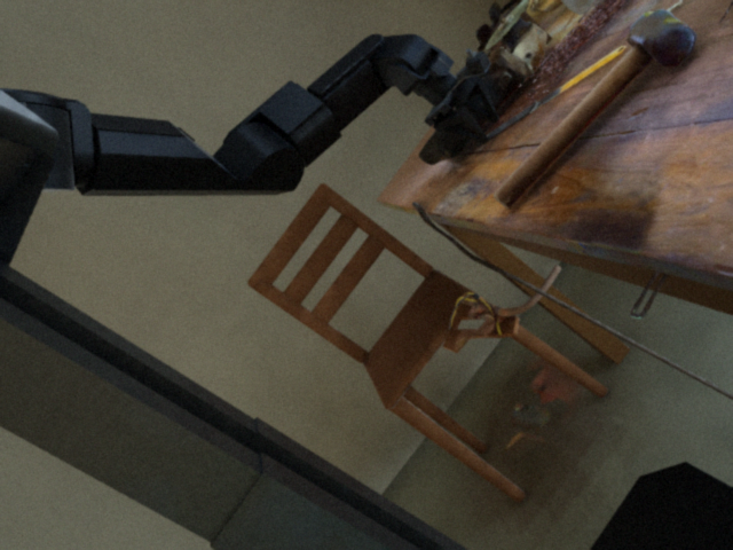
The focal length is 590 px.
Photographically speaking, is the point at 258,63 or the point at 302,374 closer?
the point at 258,63

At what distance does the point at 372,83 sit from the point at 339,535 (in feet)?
2.295

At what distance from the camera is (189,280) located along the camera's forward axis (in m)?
1.969

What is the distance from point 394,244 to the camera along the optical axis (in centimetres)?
170.7

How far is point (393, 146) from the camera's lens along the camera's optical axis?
2.006m

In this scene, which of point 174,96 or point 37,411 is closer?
point 37,411

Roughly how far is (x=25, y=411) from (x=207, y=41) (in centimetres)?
164.5

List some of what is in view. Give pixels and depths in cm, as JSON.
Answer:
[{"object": "hacksaw blade", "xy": [507, 123], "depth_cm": 95.6}, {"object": "hammer", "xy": [656, 28], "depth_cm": 60.4}, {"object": "brown chair", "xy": [423, 320], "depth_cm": 157.0}]

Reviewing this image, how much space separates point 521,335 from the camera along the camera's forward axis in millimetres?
1491

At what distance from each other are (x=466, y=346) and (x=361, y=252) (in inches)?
27.55

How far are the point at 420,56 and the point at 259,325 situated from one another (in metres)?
1.307

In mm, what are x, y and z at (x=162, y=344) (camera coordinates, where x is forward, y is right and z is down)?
(1991, -691, 234)

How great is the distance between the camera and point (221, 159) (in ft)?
2.991

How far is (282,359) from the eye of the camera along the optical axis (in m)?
2.072

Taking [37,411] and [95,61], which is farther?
[95,61]

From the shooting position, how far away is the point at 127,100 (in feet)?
6.037

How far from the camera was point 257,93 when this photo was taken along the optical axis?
1.901 m

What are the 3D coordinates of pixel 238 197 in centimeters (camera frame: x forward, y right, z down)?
(194.9, -42.2, -25.6)
